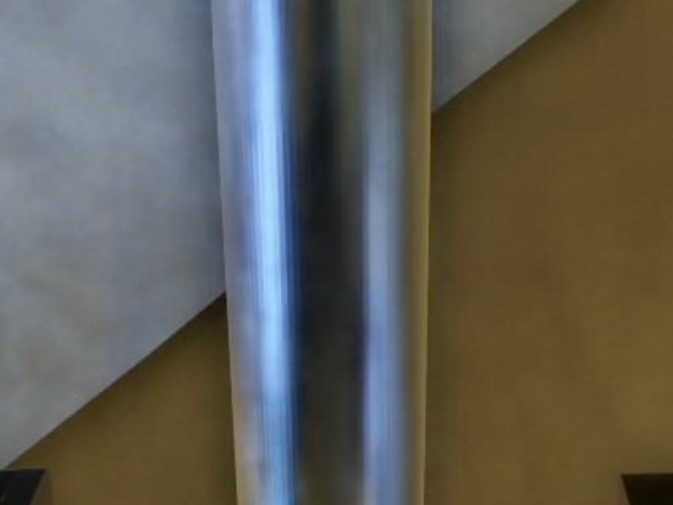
Say which is more distant from the camera: the point at column 629, row 207 or the point at column 411, row 158. -> the point at column 629, row 207
How far is the point at column 154, row 346 from where the picture was taken? A rough figure will do. -> about 18 cm
How far does the camera sit from the point at column 605, row 245? A rough figure will do. -> about 18 cm
From this vantage point, how far off is the point at column 554, row 294? A rough figure will do. -> about 18 cm
Please verify whether the lens is less than 30 cm from the point at column 440, row 386. -> yes
